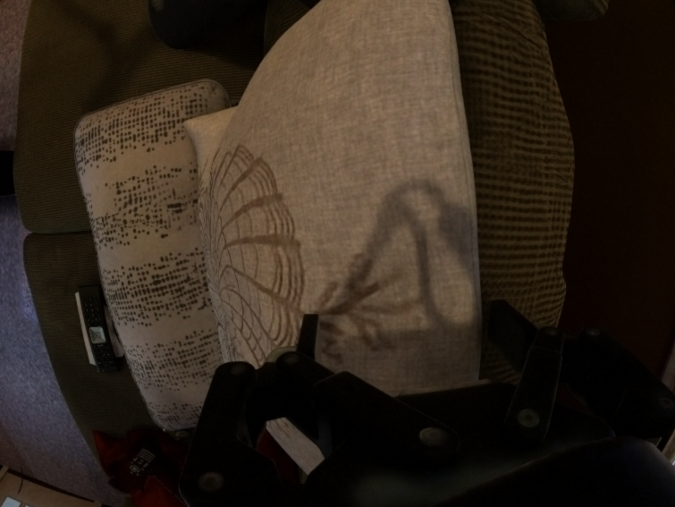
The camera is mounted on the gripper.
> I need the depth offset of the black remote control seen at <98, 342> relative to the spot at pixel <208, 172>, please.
185 millimeters.
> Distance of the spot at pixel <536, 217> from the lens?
184 millimeters.
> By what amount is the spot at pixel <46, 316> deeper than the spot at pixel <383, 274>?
373 millimeters.
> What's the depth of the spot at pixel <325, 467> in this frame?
65 millimeters.
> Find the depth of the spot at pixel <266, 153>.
181 millimeters.
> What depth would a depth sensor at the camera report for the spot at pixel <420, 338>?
147 millimeters.
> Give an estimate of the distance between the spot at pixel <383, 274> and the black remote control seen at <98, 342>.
664 millimeters.
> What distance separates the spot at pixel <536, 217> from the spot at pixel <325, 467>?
191 millimeters.
